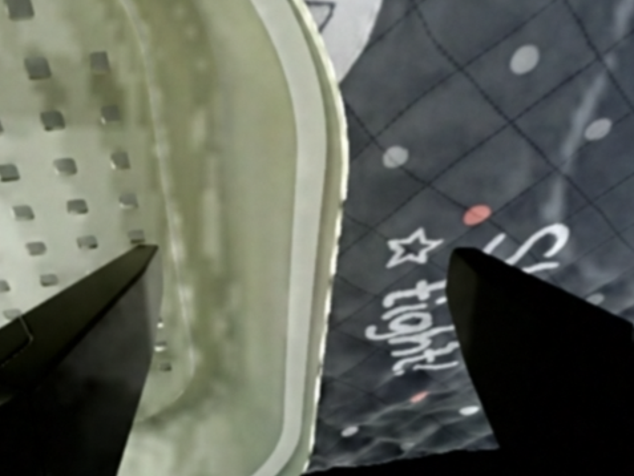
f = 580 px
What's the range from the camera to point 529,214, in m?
Approximately 0.227 meters.
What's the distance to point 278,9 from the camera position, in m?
Approximately 0.099 meters.
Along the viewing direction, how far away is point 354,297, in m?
Approximately 0.244 meters.
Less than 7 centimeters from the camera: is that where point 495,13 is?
No.
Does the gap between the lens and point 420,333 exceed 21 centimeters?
Yes.
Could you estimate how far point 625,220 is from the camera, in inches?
Approximately 9.7 inches.
